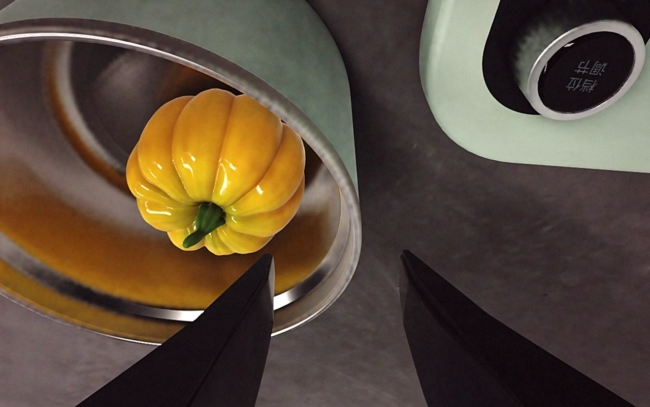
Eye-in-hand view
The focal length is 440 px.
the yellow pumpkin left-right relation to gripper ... left
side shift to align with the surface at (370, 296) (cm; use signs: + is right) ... +3.2
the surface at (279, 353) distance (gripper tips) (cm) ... 30.8
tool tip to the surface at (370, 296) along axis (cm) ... 14.0
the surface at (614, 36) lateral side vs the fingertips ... right
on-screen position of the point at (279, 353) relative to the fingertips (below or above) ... below
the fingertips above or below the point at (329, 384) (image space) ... above
